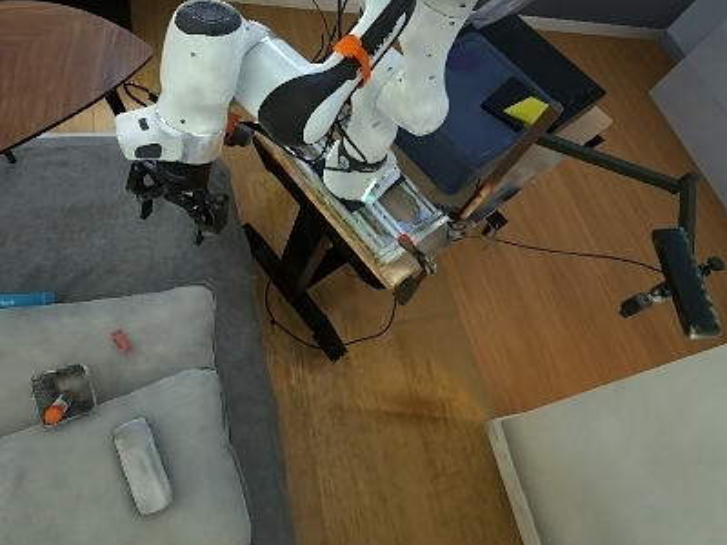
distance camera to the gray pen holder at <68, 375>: 3.3 ft
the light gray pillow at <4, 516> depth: 2.6 ft
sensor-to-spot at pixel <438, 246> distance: 4.5 ft
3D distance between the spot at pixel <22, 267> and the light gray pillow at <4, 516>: 2.2 ft
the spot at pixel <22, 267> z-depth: 4.1 ft
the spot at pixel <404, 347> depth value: 6.8 ft
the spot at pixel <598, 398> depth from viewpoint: 5.0 ft
